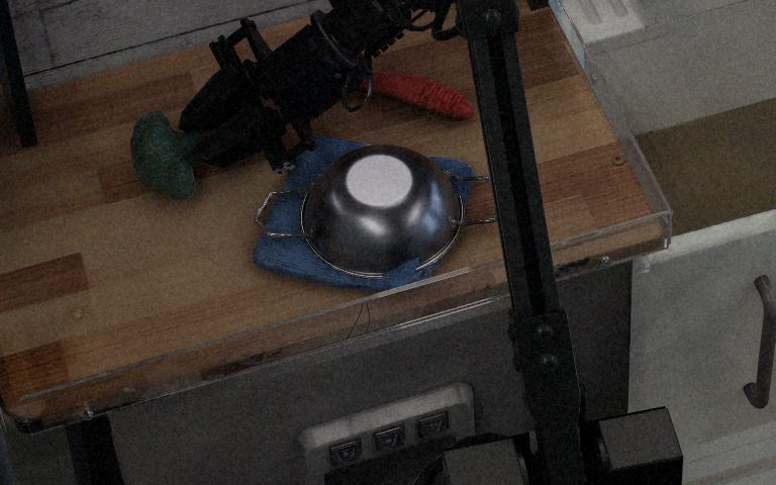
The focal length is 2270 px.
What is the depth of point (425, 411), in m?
1.405
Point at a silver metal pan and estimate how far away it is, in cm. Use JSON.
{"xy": [354, 215], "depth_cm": 130.2}
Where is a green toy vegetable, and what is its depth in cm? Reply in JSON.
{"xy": [168, 152], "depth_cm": 133.1}
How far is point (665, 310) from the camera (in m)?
1.456
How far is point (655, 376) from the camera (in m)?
1.509
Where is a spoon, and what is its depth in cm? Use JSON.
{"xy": [456, 105], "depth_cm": 138.4}
